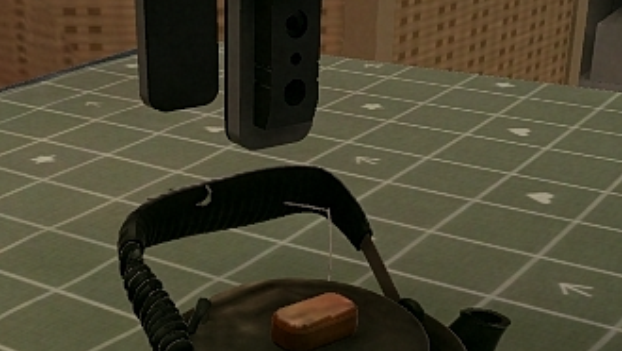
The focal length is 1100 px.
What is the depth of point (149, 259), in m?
0.479
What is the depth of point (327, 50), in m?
1.049
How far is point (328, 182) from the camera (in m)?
0.307
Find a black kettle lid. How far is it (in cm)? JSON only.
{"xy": [364, 336], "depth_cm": 26.5}
